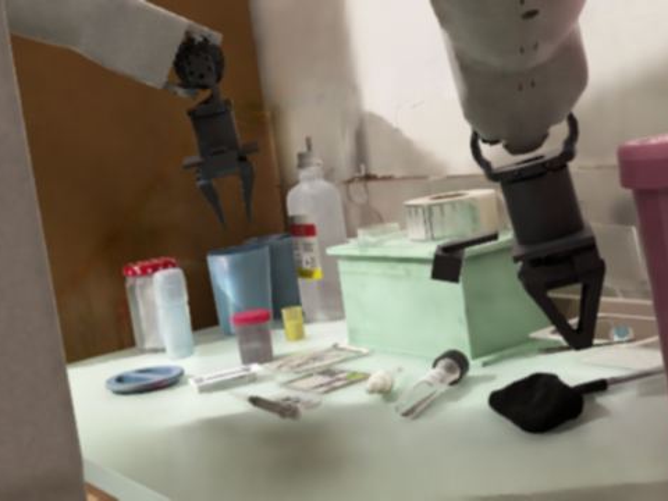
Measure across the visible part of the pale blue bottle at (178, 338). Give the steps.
Real size: about 7.1 cm
Edges: (172, 305), (182, 358)
Apparent size = sqrt((182 - 172)^2 + (358 - 305)^2) = 54 px
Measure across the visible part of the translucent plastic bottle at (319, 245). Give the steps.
Real size: about 23.5 cm
Edges: (306, 151), (331, 321)
Apparent size = sqrt((331 - 306)^2 + (321 - 151)^2) = 172 px
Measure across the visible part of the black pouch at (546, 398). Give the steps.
Real size: about 6.0 cm
Edges: (505, 418), (571, 387)
Apparent size = sqrt((571 - 505)^2 + (418 - 387)^2) = 73 px
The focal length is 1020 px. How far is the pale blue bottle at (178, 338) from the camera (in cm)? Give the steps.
Depth = focal length * real size / apparent size = 1020 * 7.1 / 54 = 134.1 cm
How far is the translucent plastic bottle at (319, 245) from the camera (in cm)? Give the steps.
Depth = focal length * real size / apparent size = 1020 * 23.5 / 172 = 139.4 cm
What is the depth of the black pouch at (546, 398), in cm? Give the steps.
Depth = focal length * real size / apparent size = 1020 * 6.0 / 73 = 83.8 cm
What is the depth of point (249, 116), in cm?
158.2
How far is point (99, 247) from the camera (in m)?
1.46
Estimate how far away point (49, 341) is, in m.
0.56
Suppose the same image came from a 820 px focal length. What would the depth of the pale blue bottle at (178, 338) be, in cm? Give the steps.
Depth = focal length * real size / apparent size = 820 * 7.1 / 54 = 107.8 cm
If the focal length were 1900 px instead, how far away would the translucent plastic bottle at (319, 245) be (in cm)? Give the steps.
Depth = focal length * real size / apparent size = 1900 * 23.5 / 172 = 259.6 cm
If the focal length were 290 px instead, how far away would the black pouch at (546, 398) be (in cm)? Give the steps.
Depth = focal length * real size / apparent size = 290 * 6.0 / 73 = 23.8 cm
